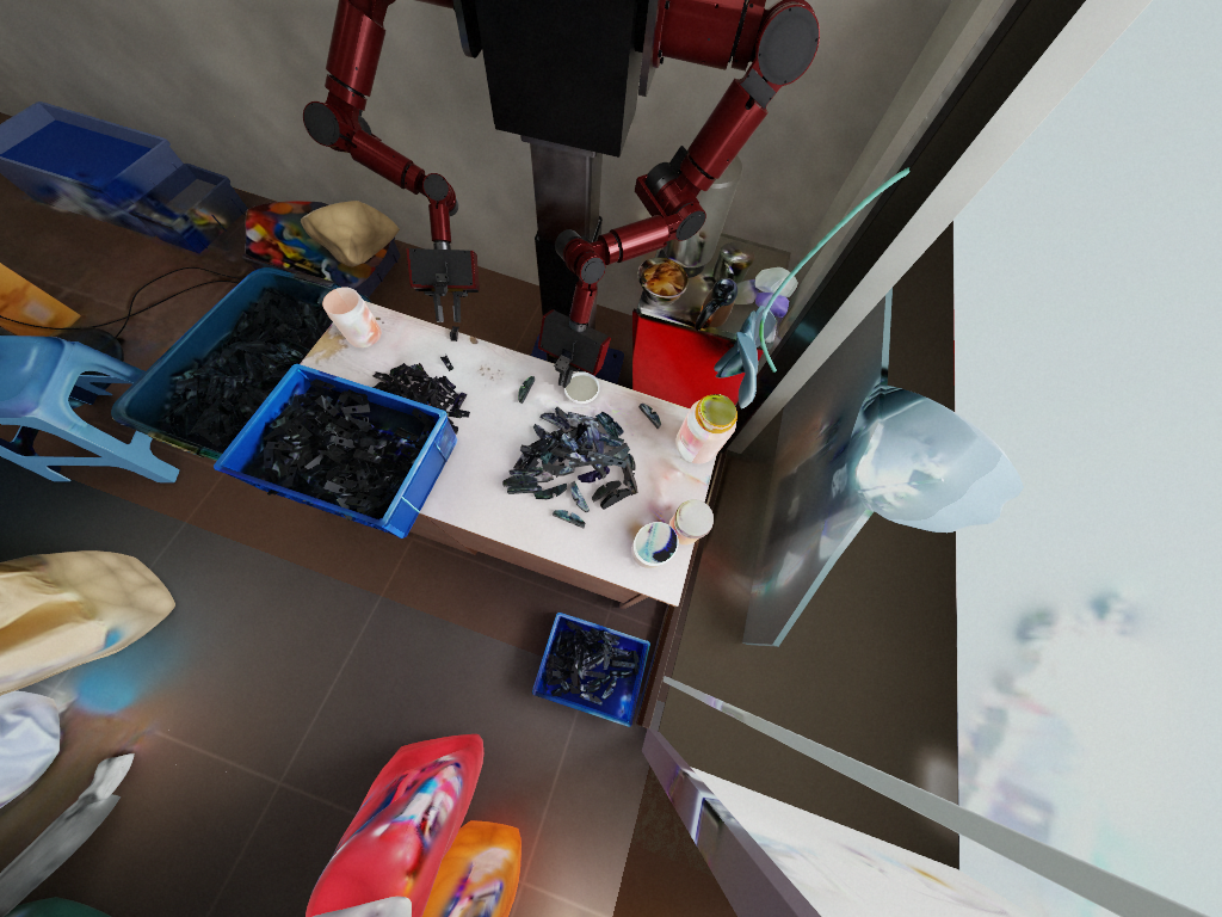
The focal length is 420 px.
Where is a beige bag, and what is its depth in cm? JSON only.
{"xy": [38, 611], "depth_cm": 112.2}
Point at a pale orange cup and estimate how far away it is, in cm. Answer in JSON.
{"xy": [357, 314], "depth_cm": 95.0}
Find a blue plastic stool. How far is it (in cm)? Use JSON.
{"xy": [49, 386], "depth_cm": 126.5}
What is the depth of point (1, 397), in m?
1.217
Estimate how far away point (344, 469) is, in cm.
80.9
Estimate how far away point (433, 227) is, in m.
0.945
